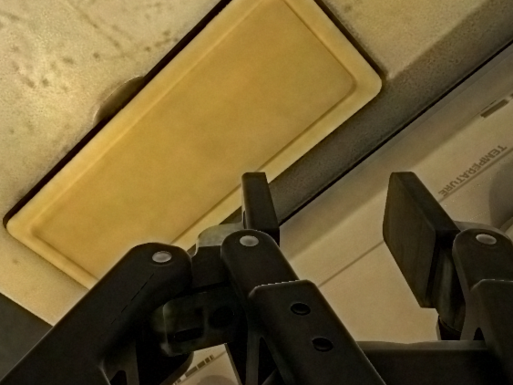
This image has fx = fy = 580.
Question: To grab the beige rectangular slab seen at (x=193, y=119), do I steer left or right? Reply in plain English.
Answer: Relative to the end effector, the beige rectangular slab seen at (x=193, y=119) falls on the left.

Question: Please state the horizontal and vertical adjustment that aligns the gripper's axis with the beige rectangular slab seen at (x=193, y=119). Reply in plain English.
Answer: Aligning the claw with the beige rectangular slab seen at (x=193, y=119) in the tool frame takes 4.3 cm to the left and 2.4 cm down.

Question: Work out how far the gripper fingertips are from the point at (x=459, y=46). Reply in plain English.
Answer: From the fingertips, the distance to the point at (x=459, y=46) comes to 17.9 cm.

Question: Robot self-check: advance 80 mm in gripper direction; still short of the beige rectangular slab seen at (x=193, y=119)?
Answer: yes

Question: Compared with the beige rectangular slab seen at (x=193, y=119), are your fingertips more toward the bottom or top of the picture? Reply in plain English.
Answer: The fingertips are closer to the bottom edge than the beige rectangular slab seen at (x=193, y=119).

